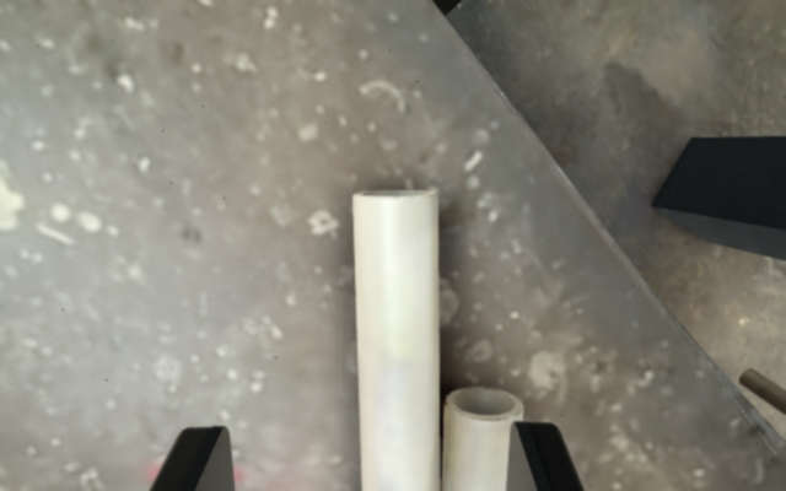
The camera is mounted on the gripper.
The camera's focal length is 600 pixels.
What's the along-axis gap between the gripper tips and the long pale tube at <393, 334>? (in centimetres)
About 5.1 centimetres.
Is it an upward or downward move in the gripper's image to point at the surface at <109, 134>?
In the picture, up.
What is the current distance between the fingertips and the surface at <650, 457>? (in centimetres)
About 13.2 centimetres from the surface at <650, 457>.
How far should you strafe to line up with the long pale tube at <393, 334>? (in centimetres)
0.4 centimetres to the right or so.
